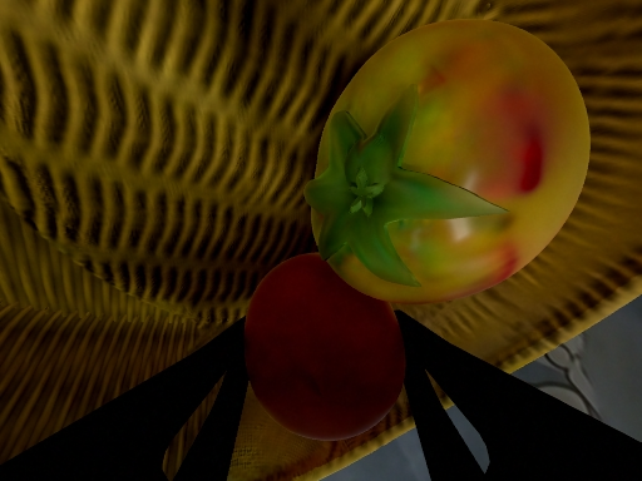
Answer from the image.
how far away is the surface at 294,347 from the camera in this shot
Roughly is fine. Around 0.07 m.
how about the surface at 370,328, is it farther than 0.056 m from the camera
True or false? True.
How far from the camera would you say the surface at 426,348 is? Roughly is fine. Around 0.08 m.
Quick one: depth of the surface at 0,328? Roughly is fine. Around 0.09 m.
